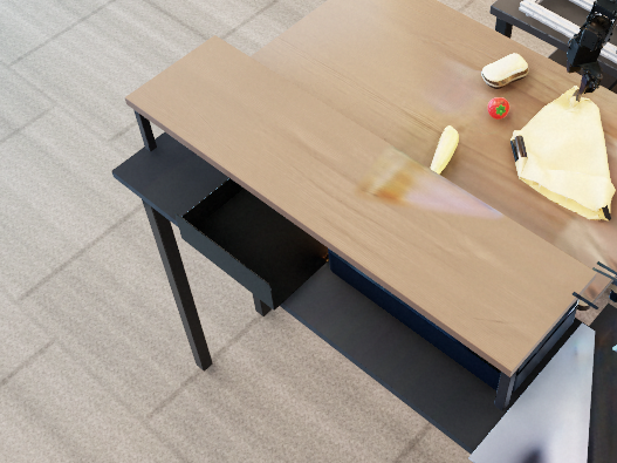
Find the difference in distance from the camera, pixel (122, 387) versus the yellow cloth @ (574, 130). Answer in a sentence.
The gap is 0.61 m.

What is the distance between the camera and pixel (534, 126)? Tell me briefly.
Roughly 1.57 m from the viewpoint.

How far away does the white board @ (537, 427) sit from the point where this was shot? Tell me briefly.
Estimated at 1.26 m.

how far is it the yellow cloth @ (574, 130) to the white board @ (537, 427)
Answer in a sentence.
I'd say 0.55 m.

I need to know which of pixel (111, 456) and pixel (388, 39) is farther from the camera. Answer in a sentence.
Pixel (111, 456) is more distant.

